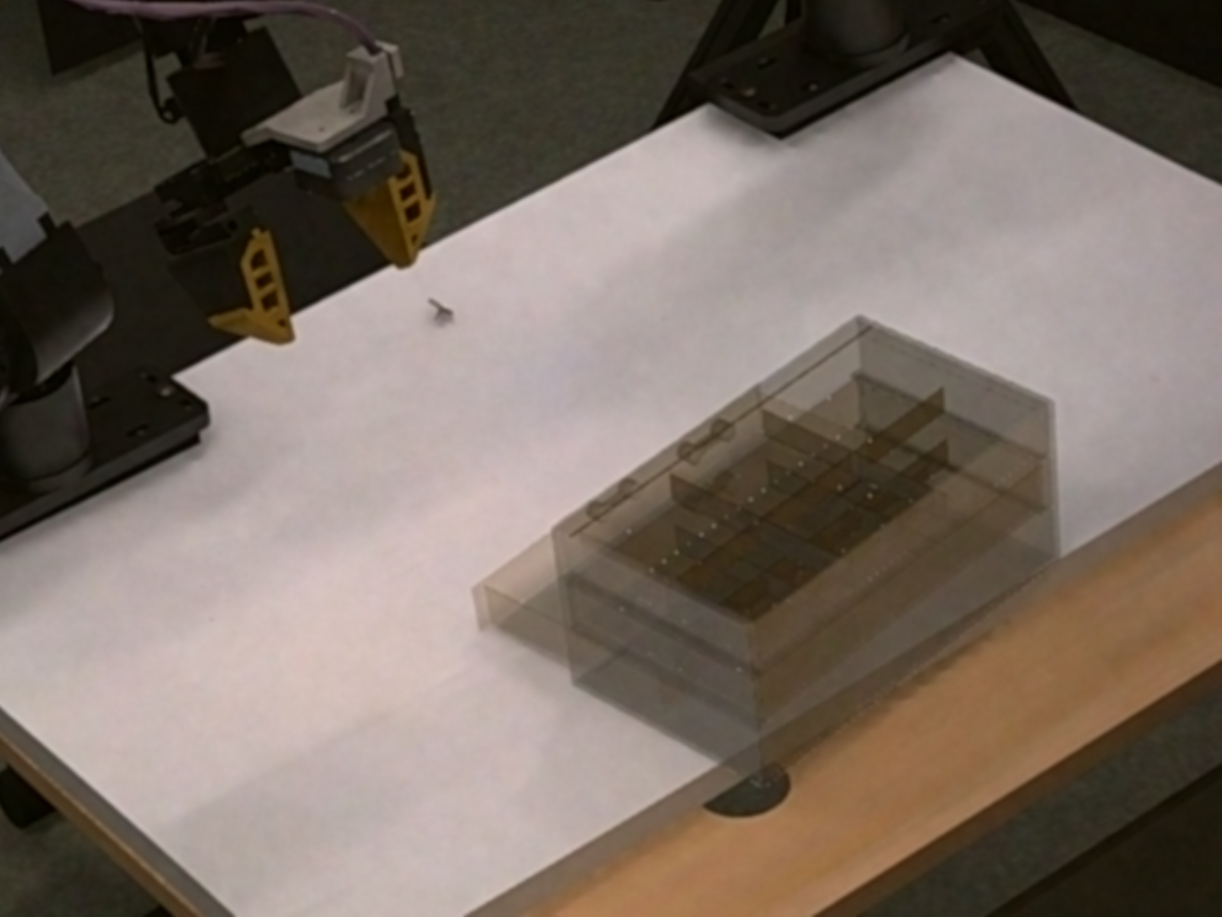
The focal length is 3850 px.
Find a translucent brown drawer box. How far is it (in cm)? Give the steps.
Pixel: (651, 614)
Opposite edges: (601, 700), (1016, 385)
Size in pixels = √((1016 - 601)² + (700 - 385)²) = 521 px
True size ≈ 26.7 cm
Depth = focal length × true size / size in pixels = 3850 × 26.7 / 521 = 197.3 cm
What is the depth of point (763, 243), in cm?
230.5
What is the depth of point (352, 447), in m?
2.191
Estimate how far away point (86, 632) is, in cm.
207.7
